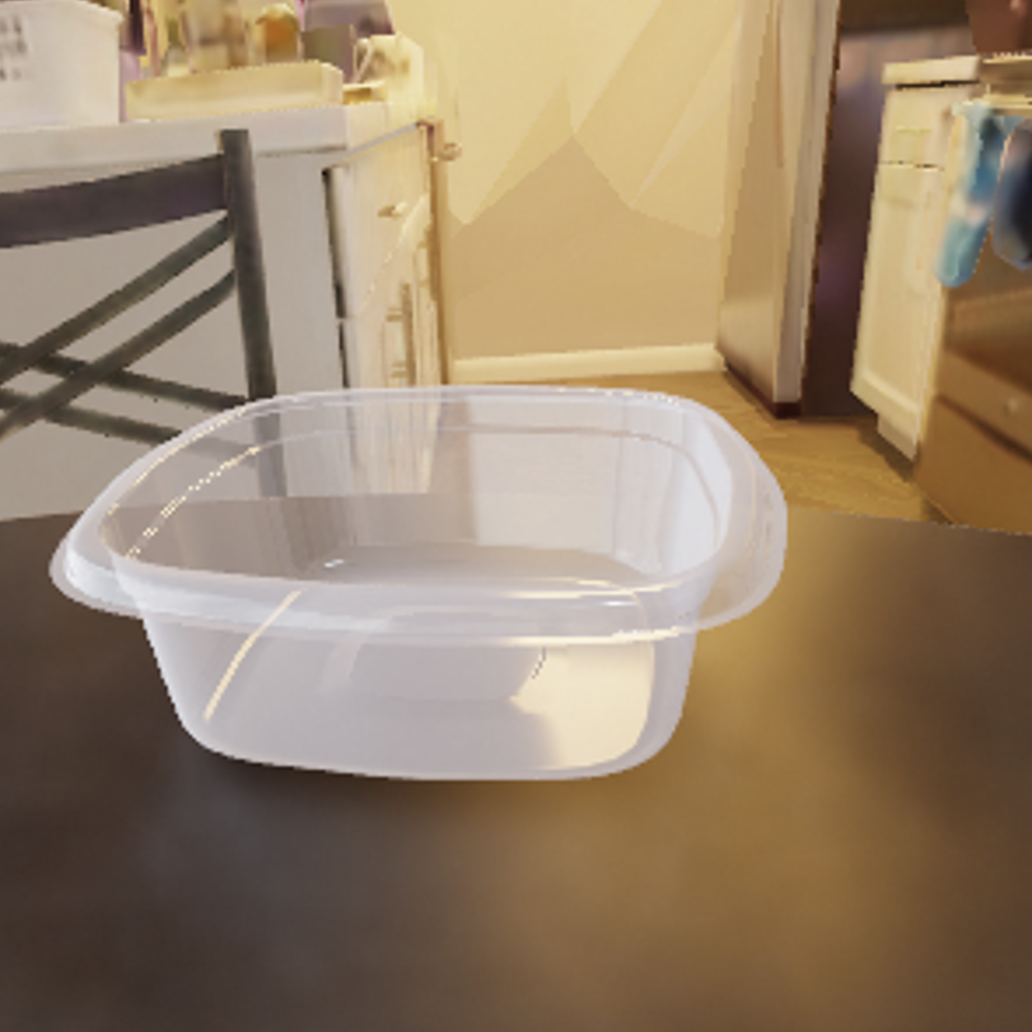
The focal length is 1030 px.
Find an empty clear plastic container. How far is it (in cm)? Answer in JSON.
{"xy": [596, 512], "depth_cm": 34.2}
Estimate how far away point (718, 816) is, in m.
0.226
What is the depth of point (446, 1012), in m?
0.183
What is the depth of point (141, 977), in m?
0.196
